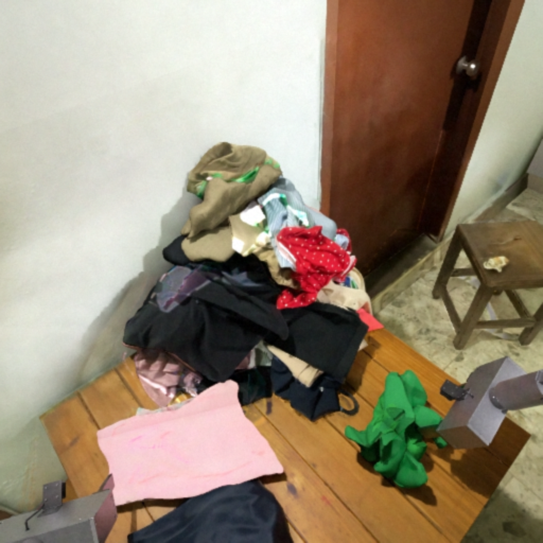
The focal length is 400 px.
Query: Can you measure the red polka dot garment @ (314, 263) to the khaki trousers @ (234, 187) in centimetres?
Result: The distance from the red polka dot garment @ (314, 263) to the khaki trousers @ (234, 187) is 23.5 cm.
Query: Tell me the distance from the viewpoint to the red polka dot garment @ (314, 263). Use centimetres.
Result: Seen from the camera, the red polka dot garment @ (314, 263) lies at a depth of 83.9 cm.
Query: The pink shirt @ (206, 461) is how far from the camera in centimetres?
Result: The photo places the pink shirt @ (206, 461) at a depth of 80.4 cm.
